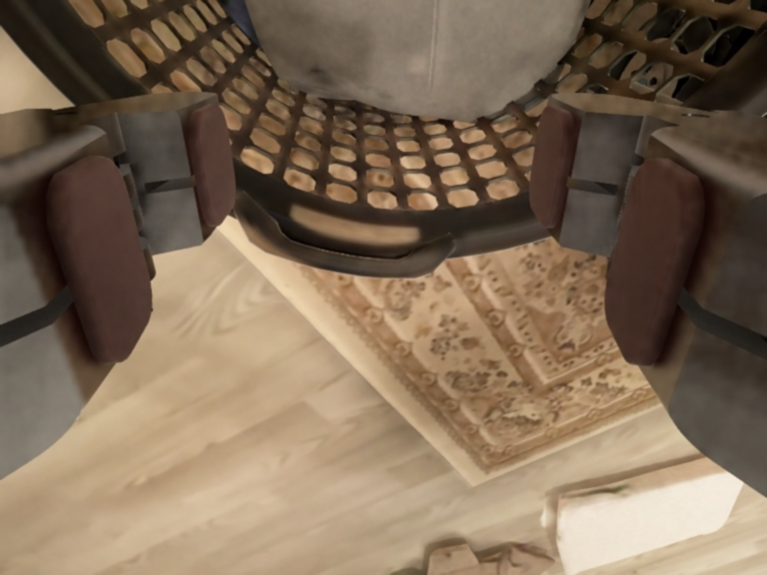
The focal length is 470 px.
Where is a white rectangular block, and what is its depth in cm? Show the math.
Location: (644, 526)
Opposite edges: (556, 536), (739, 490)
Span in pixels = sqrt((739 - 556)^2 + (536 - 490)^2) = 189 px
True span ≈ 41.8 cm
Depth = focal length * true span / span in pixels = 470 * 41.8 / 189 = 103.9 cm
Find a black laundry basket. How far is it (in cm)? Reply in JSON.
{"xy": [34, 25], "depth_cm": 21.9}
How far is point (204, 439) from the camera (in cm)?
88.2
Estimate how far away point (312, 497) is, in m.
1.031
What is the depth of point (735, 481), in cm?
102.3
